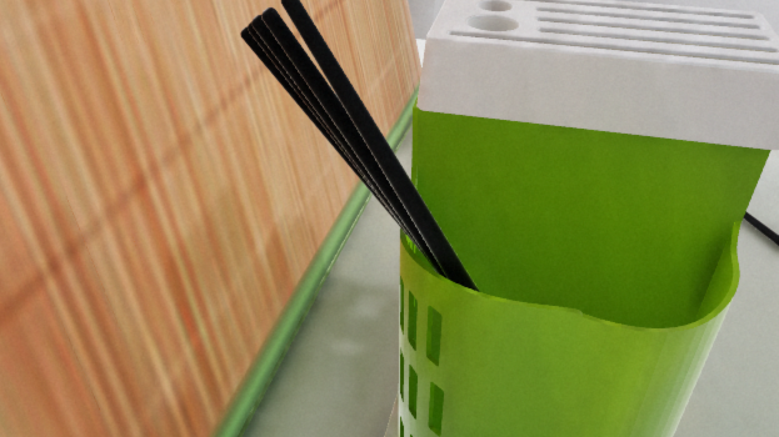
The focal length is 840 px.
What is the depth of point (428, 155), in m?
0.307
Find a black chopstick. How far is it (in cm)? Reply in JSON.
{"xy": [412, 196], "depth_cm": 24.2}
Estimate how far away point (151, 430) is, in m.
0.323
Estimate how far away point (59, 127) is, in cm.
28.6
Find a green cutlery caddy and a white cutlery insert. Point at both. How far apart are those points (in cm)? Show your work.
Green cutlery caddy: at (487, 380), depth ≈ 25.6 cm
White cutlery insert: at (532, 73), depth ≈ 28.2 cm
Difference across the image ≈ 10.1 cm
Depth difference = 28.2 − 25.6 = 2.6 cm
Distance = √(difference across the image² + depth difference²) = √(10.1² + 2.6²) = 10.4 cm
